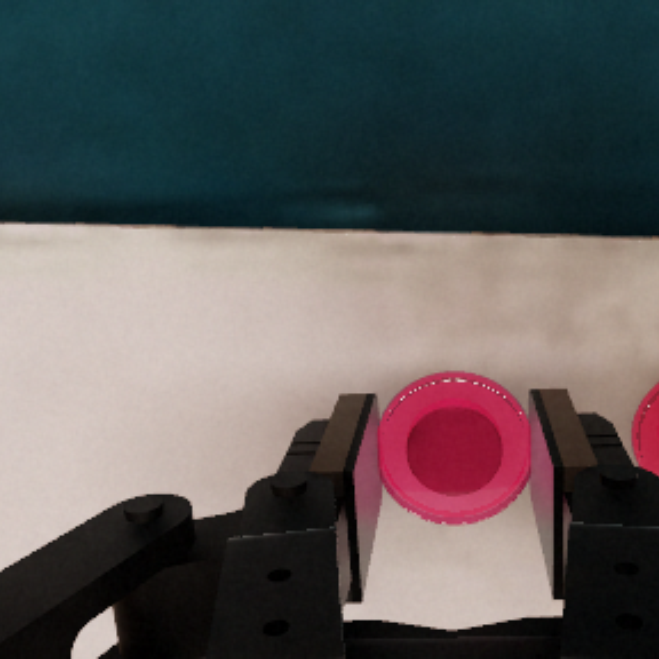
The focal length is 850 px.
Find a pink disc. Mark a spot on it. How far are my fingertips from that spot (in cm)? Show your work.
Where the fingertips would meet: pixel (454, 453), depth ≈ 15.5 cm
Pink disc: pixel (477, 431), depth ≈ 15.4 cm
Ahead = object depth - fingertip depth = 15.4 - 15.5 = -0.1 cm
Right of the fingertips ≈ 0.4 cm
Down from the fingertips ≈ -0.4 cm
Distance = √(ahead² + right² + down²) = √((-0.1)² + 0.4² + (-0.4)²) = 0.6 cm
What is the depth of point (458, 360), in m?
0.178
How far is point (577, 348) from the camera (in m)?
0.177
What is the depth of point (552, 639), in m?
0.085
